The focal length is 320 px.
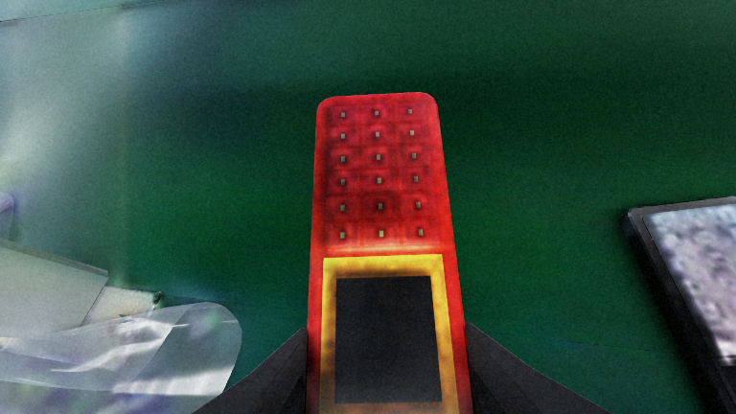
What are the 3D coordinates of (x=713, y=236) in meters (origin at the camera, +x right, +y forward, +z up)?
(0.163, 0.150, -0.014)

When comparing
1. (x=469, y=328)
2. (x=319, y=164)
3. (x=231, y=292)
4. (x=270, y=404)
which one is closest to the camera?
(x=270, y=404)

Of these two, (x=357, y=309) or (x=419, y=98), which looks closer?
(x=357, y=309)

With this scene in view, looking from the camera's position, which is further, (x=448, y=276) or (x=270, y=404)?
(x=448, y=276)

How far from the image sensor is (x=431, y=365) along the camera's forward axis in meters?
0.10

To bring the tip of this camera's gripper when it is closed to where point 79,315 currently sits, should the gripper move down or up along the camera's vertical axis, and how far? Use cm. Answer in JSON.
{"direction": "down", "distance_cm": 2.1}

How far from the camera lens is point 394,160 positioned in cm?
12.4

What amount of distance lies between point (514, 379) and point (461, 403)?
0.03 m

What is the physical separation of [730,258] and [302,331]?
19.1 centimetres

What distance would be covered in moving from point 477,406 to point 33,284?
0.738 feet

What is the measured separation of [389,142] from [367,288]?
5.8cm

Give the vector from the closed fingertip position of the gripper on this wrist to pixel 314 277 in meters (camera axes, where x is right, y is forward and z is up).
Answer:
(-0.024, 0.000, 0.021)

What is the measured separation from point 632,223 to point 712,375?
0.07m

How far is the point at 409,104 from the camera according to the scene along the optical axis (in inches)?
5.24

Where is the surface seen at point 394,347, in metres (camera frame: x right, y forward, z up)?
(0.008, 0.100, -0.044)

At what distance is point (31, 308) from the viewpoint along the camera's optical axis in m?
0.17

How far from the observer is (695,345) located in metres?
0.13

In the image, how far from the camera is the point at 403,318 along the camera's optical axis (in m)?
0.10

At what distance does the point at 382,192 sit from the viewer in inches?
4.70

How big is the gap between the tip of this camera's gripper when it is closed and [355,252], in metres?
0.03

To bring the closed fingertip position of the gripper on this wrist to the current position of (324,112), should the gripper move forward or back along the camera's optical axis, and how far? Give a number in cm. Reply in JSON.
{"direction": "forward", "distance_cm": 2.5}

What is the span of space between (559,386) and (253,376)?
0.07 m

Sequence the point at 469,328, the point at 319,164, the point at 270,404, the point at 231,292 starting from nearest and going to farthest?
the point at 270,404, the point at 469,328, the point at 319,164, the point at 231,292

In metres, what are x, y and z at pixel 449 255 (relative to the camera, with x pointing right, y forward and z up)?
(0.028, 0.110, -0.017)

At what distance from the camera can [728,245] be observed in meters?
0.15

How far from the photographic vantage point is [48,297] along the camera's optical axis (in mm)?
178

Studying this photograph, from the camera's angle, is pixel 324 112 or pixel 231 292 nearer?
pixel 324 112
